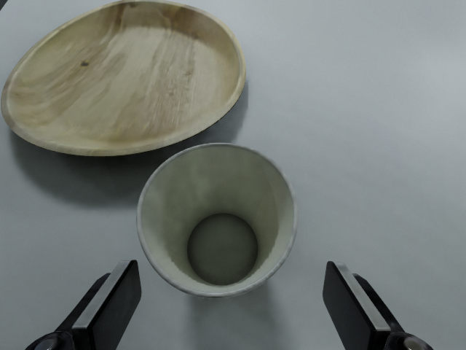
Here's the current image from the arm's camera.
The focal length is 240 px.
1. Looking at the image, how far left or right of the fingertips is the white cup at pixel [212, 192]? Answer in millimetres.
Left 14 mm.
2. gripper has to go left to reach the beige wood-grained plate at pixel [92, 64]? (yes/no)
Yes.
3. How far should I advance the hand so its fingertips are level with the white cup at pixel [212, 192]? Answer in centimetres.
5.8 cm.
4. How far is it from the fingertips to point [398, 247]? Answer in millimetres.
155 mm.
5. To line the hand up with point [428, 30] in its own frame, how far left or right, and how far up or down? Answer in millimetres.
Right 280 mm, then up 178 mm.
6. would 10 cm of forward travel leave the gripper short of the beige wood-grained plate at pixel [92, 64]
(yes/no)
Yes.
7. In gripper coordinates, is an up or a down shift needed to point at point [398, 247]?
Down.
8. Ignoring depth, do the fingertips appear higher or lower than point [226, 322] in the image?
Higher.
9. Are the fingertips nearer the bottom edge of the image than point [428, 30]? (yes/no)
Yes.
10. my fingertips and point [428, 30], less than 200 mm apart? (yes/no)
No.
